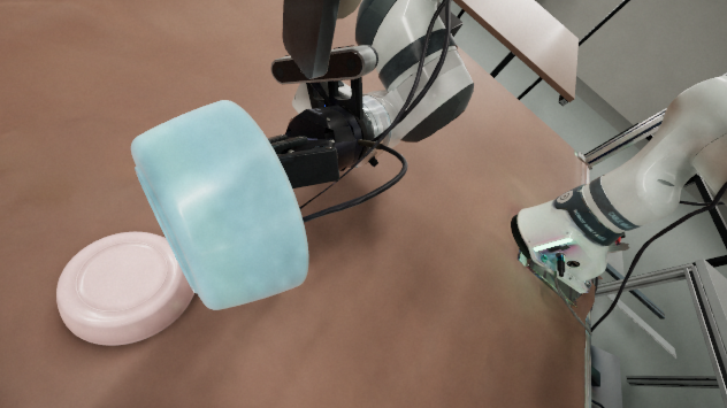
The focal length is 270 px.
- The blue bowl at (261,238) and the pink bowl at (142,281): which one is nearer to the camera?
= blue bowl
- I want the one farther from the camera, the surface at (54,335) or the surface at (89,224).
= surface at (89,224)
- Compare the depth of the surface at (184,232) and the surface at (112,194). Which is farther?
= surface at (112,194)
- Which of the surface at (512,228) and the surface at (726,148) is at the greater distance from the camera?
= surface at (512,228)
